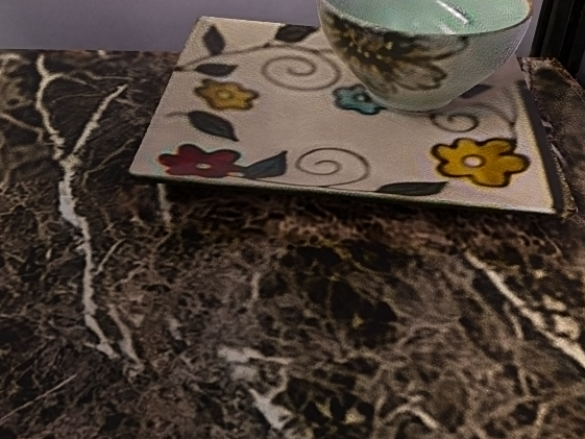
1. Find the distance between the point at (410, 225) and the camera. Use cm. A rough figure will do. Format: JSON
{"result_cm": 38}
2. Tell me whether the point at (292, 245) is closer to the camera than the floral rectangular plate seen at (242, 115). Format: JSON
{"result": true}
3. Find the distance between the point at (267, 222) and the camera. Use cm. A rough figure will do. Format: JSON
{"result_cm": 38}
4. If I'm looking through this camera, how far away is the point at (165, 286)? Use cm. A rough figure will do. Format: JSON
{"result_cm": 33}
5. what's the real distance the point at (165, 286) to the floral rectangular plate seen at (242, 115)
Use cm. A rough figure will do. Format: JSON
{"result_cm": 14}
